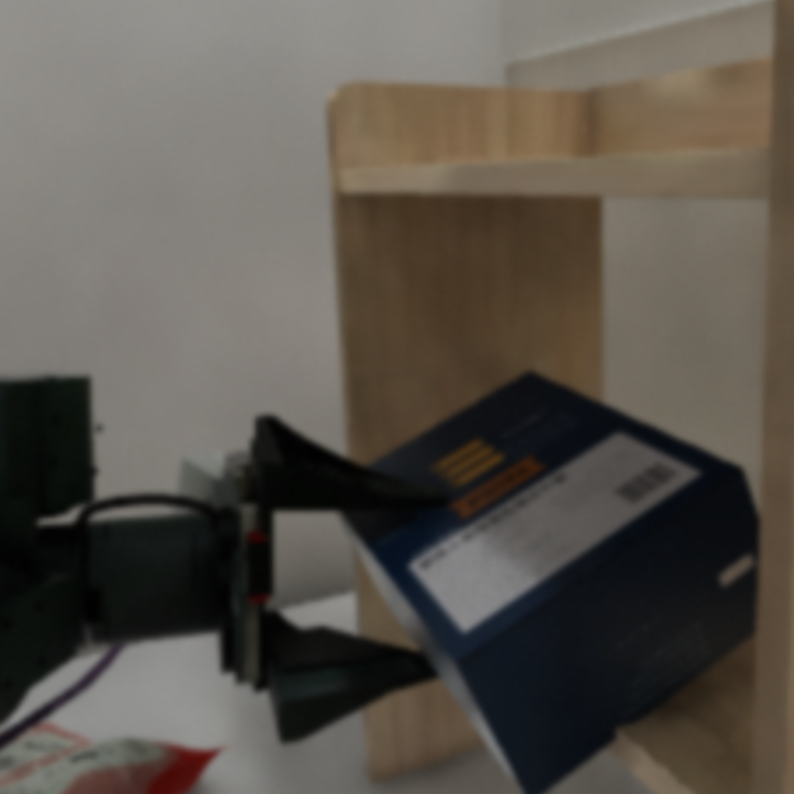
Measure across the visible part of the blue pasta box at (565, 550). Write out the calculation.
Physical span ≈ 14.2 cm
Endpoints: (423, 652), (705, 451)
Span in pixels = √((705 − 423)² + (652 − 451)²) = 346 px
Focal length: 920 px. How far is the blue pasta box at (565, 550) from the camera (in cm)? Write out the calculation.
Depth = focal length × physical span ÷ span in pixels = 920 × 14.2 ÷ 346 = 37.8 cm
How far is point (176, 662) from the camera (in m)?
0.82
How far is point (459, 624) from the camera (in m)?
0.34
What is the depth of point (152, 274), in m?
0.87
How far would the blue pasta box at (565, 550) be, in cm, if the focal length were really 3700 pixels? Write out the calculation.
Depth = focal length × physical span ÷ span in pixels = 3700 × 14.2 ÷ 346 = 151.8 cm
